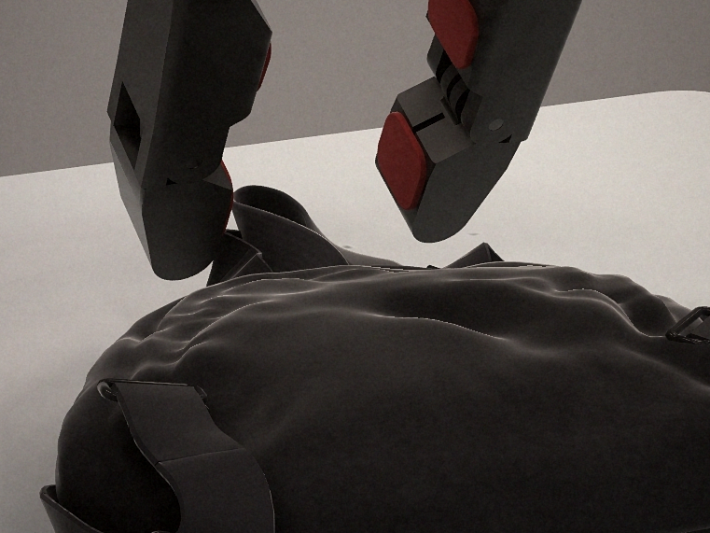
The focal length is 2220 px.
From where the picture was taken, the surface at (550, 451) is about 587 mm away.
Measured from the camera, the surface at (481, 385) is 607 mm away.
The surface at (259, 422) is at a depth of 603 mm.
In this photo, of the surface at (402, 198) and the surface at (244, 307), the more distant one is the surface at (402, 198).
